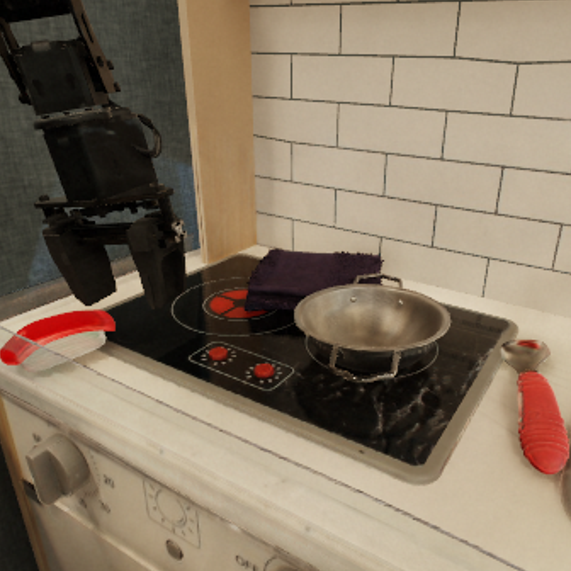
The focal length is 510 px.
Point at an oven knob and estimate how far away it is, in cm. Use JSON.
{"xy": [51, 464], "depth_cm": 31.5}
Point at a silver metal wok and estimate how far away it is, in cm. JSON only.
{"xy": [330, 322], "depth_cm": 35.8}
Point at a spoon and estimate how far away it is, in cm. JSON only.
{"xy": [524, 354], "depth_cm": 34.5}
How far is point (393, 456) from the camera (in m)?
0.250
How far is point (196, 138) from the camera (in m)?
0.442
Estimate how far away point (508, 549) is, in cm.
20.8
